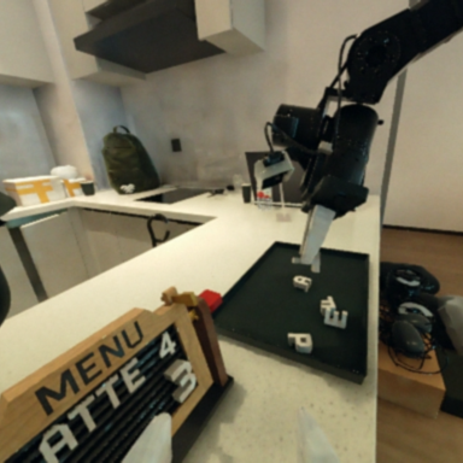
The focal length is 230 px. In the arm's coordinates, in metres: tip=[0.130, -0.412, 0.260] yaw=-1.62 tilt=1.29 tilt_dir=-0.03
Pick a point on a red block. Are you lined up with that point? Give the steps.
Red block: at (207, 296)
Where the gripper would land if it went straight down: below the image
Error right in the image ≈ -0.046 m
Error up in the image ≈ 0.176 m
Image right, in the arm's axes = (cos(yaw), sin(yaw)) = (cos(-1.62), sin(-1.62)) = (-0.049, -0.999)
Image up, in the arm's axes = (-sin(yaw), cos(yaw)) = (0.999, -0.049)
Move = error right × image right + error up × image up = -0.046 × (-0.049, -0.999) + 0.176 × (0.999, -0.049) = (0.178, 0.037) m
New position = tip + move = (0.130, -0.412) + (0.178, 0.037) = (0.308, -0.375) m
Length of the move = √(0.178² + 0.037²) = 0.182 m
Lined up (within 0.02 m)? 0.182 ≥ 0.02, so no
